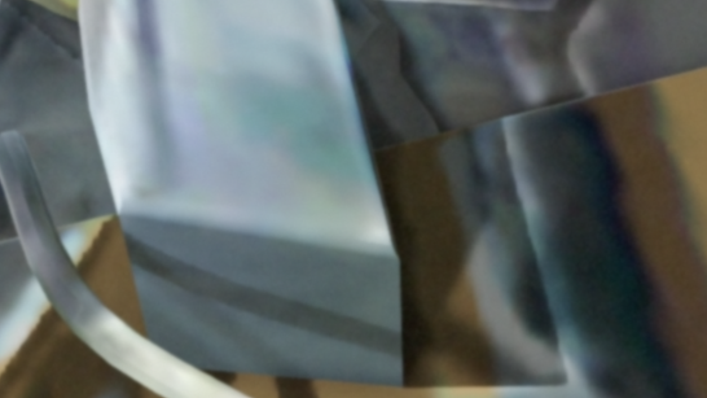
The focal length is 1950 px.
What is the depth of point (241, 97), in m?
0.388
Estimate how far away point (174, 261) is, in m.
0.381
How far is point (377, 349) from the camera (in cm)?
39.0
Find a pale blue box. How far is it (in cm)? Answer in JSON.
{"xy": [215, 1], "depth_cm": 40.6}
